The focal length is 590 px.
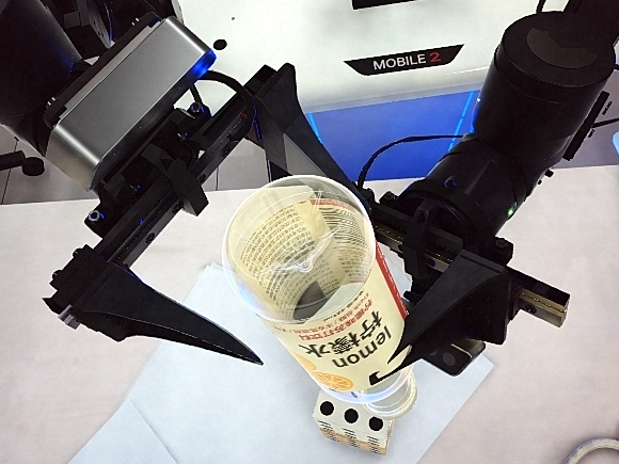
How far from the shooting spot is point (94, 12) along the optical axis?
0.341 metres

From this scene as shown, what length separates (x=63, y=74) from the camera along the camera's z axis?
29.2 centimetres

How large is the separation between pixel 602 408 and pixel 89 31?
51.7 centimetres

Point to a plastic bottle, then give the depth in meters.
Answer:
(291, 237), 0.243 meters

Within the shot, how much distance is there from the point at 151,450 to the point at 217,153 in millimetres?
371

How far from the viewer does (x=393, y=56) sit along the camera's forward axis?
73.5cm

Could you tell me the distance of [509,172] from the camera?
35.0 cm

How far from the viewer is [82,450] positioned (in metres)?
0.569

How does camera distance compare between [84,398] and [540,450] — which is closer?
[540,450]

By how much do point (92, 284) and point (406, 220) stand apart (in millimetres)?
177

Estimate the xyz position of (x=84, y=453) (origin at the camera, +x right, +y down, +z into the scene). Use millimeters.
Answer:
(-216, 213, 567)

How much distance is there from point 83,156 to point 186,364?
1.381 ft

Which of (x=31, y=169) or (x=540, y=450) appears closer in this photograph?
(x=540, y=450)

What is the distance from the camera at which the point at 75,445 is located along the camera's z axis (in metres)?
0.575

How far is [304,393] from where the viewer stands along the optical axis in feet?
1.868

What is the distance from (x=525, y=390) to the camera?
54.9 cm

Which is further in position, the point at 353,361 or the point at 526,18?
the point at 526,18

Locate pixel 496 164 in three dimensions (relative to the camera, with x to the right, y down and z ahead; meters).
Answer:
(0.111, -0.040, 0.348)
